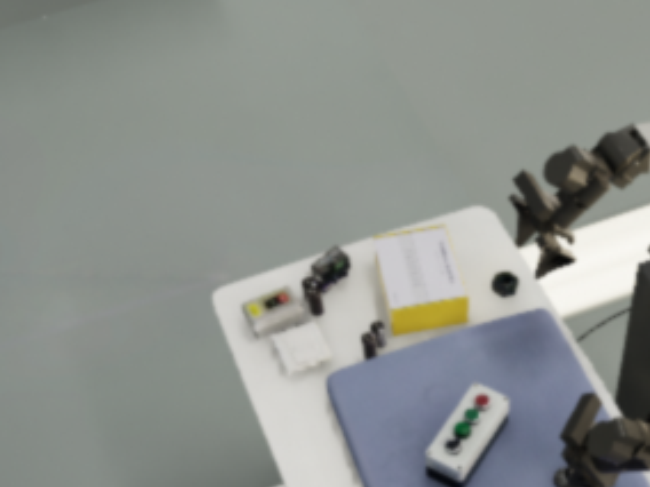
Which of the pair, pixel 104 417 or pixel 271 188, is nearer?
pixel 104 417

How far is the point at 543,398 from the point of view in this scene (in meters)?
2.380

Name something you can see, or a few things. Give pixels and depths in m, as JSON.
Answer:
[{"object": "button box", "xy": [461, 453], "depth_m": 2.241}, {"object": "grey switch box", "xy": [273, 316], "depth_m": 2.538}]

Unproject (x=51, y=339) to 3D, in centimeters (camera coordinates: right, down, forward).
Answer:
(-71.5, 25.1, 352.1)

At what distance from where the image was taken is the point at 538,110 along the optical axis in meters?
3.941

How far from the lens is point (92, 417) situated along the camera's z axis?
3.350 metres

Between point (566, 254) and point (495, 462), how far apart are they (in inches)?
14.75

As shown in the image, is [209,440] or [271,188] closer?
[209,440]

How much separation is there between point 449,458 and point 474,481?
8.0cm

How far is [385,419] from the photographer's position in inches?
93.55

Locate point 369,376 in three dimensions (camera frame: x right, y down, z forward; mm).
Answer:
(81, 240, 2441)

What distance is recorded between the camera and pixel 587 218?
3.658m

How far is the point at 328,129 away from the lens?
395.7cm

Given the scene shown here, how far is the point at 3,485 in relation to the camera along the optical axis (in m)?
3.237

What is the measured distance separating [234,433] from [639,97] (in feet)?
5.185

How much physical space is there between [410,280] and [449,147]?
1.391 metres

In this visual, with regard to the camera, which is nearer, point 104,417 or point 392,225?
point 104,417

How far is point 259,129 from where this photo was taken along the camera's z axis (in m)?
3.978
